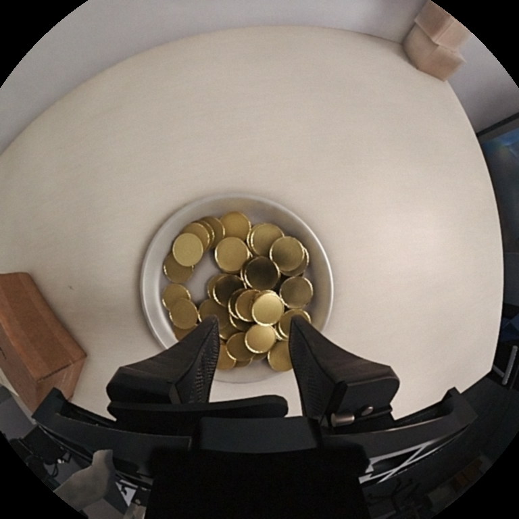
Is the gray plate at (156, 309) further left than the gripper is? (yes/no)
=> Yes.
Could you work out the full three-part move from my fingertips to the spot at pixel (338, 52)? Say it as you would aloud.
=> Right thirteen centimetres; up thirty-two centimetres; forward eighteen centimetres.
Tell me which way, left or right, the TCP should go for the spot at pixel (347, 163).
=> Right.
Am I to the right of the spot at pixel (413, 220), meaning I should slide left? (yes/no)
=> No.
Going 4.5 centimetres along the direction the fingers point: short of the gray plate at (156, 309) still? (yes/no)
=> Yes.
